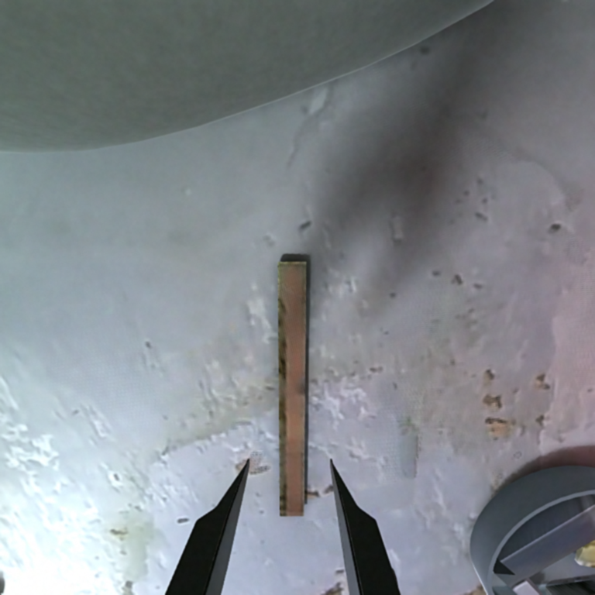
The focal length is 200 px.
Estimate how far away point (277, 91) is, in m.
0.087
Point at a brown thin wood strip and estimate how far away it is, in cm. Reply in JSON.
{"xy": [295, 318], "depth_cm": 15.6}
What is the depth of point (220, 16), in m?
0.053
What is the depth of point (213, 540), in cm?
6.9
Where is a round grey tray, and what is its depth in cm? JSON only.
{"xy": [486, 541], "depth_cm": 17.9}
